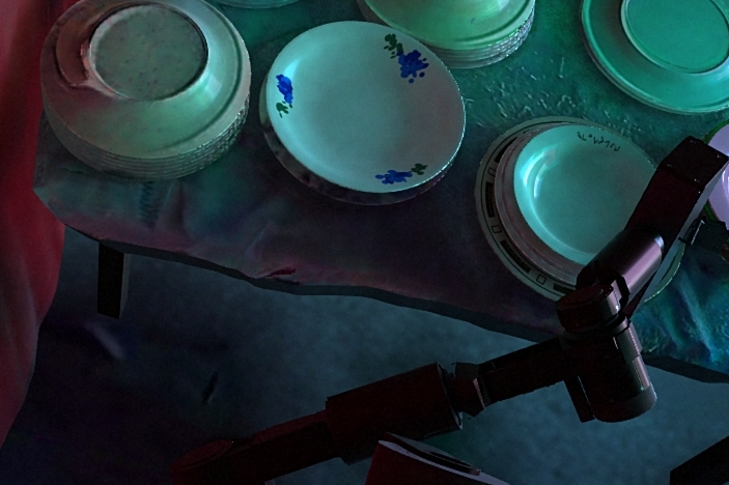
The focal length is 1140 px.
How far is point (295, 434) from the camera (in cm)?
97.8
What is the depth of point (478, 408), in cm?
94.5
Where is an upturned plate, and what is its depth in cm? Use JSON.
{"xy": [654, 31], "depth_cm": 147.5}
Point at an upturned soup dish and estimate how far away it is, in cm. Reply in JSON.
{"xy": [107, 61], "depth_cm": 128.0}
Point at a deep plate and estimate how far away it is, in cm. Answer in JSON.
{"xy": [520, 245], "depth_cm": 127.1}
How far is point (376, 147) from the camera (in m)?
1.333
